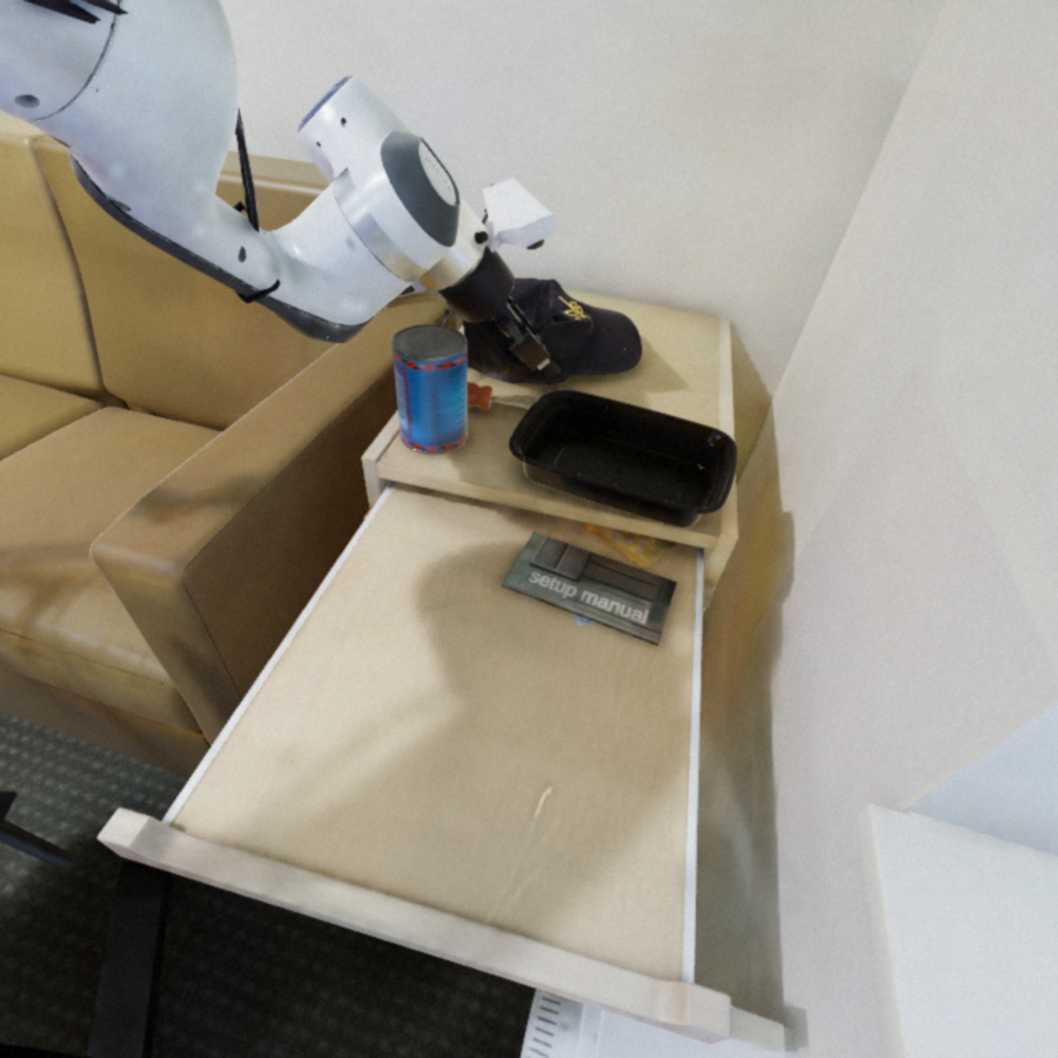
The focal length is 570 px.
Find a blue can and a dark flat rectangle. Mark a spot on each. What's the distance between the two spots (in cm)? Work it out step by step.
Blue can: at (441, 350), depth ≈ 56.0 cm
Dark flat rectangle: at (642, 595), depth ≈ 54.4 cm
Difference in the image plane ≈ 30.6 cm
Depth difference = 56.0 − 54.4 = 1.6 cm
Total distance = √(difference in the image plane² + depth difference²) = √(30.6² + 1.6²) = 30.6 cm
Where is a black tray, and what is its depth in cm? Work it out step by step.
Pixel: (588, 466)
Edges: (518, 425), (731, 488)
Size in the image = √((731 − 518)² + (488 − 425)²) = 222 px
Physical size ≈ 22.3 cm
Distance from the camera = focal length × physical size ÷ size in the image = 570 × 22.3 ÷ 222 = 57.3 cm
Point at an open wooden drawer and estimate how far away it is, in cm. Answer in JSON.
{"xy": [529, 754], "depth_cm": 42.9}
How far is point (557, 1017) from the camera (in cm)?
39.8
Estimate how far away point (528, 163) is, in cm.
87.2
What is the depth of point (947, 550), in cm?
36.5
